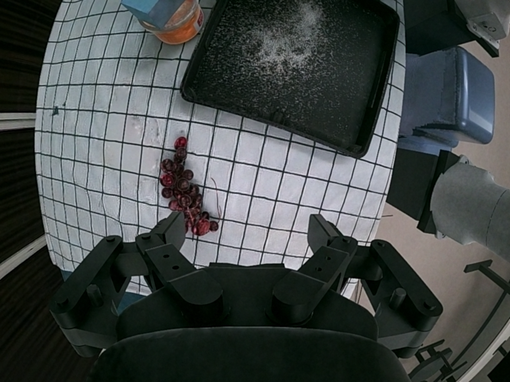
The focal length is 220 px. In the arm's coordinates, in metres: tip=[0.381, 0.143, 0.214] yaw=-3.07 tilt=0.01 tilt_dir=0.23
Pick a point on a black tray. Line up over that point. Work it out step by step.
Black tray: pixel (240, 68)
Where the gripper would land: (248, 172)
Gap right in the picture ≈ -0.016 m
Gap up in the picture ≈ 0.157 m
Picture right, in the arm's axes = (cos(yaw), sin(yaw)) = (cos(-3.07), sin(-3.07)) = (-0.997, -0.072)
Picture up, in the arm's axes = (-sin(yaw), cos(yaw)) = (0.072, -0.997)
Move = gap right × picture right + gap up × picture up = -0.016 × (-0.997, -0.072) + 0.157 × (0.072, -0.997) = (0.027, -0.155) m
New position = tip + move = (0.381, 0.143) + (0.027, -0.155) = (0.408, -0.012) m
Length of the move = √(0.027² + (-0.155)²) = 0.157 m
Lined up to begin with (within 0.02 m)? 0.157 ≥ 0.02, so no
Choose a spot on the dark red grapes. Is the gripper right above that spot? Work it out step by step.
Dark red grapes: pixel (186, 207)
Where the gripper would land: (248, 172)
Gap right in the picture ≈ -0.089 m
Gap up in the picture ≈ -0.047 m
Picture right, in the arm's axes = (cos(yaw), sin(yaw)) = (cos(-3.07), sin(-3.07)) = (-0.997, -0.072)
Picture up, in the arm's axes = (-sin(yaw), cos(yaw)) = (0.072, -0.997)
Move = gap right × picture right + gap up × picture up = -0.089 × (-0.997, -0.072) + (-0.047) × (0.072, -0.997) = (0.085, 0.053) m
New position = tip + move = (0.381, 0.143) + (0.085, 0.053) = (0.466, 0.196) m
Length of the move = √(0.085² + 0.053²) = 0.100 m
Lined up (within 0.02 m)? 0.100 ≥ 0.02, so no
